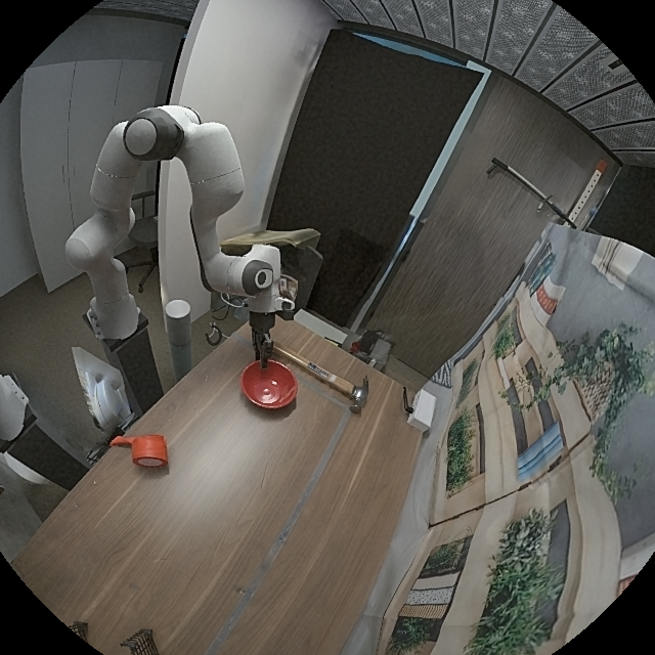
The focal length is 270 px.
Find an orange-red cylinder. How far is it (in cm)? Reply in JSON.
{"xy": [149, 454], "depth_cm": 46.1}
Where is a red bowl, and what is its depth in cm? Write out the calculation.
Position in the image: (273, 389)
Edge pixels: (240, 383), (297, 383)
Size in pixels = 297 - 240 = 57 px
Actual size ≈ 16.4 cm
Distance from the camera = focal length · actual size / size in pixels = 270 · 16.4 / 57 = 77.7 cm
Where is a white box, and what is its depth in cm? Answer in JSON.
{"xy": [416, 419], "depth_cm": 82.8}
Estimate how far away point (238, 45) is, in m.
0.768
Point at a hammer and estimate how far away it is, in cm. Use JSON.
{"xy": [357, 394], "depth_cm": 84.7}
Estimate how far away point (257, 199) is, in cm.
184.2
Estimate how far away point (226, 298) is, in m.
2.075
